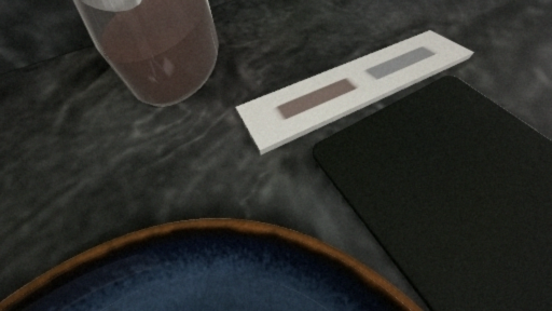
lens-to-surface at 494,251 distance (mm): 103
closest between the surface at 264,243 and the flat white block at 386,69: surface at 264,243
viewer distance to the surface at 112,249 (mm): 86
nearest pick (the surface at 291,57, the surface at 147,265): surface at 147,265
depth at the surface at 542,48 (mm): 185
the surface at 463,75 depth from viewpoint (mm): 170
